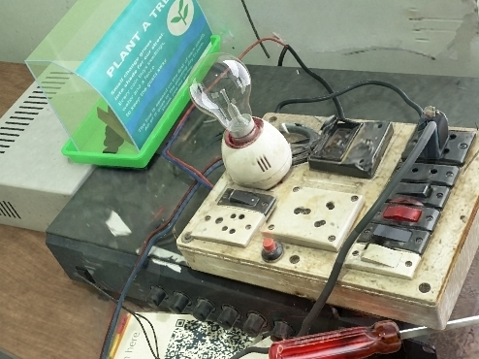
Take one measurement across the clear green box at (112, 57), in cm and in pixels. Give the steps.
Actual span ≈ 18.9 cm
Opposite edges: (64, 15), (179, 115)
Span in pixels = √((179 − 64)² + (115 − 15)²) = 152 px
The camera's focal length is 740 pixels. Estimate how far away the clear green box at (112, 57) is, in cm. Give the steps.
Distance = focal length × actual span ÷ span in pixels = 740 × 18.9 ÷ 152 = 92.0 cm
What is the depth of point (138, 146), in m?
0.902
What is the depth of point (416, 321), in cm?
62.3
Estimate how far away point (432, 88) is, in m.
0.840
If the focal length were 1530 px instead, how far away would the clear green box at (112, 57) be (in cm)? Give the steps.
Distance = focal length × actual span ÷ span in pixels = 1530 × 18.9 ÷ 152 = 190.2 cm
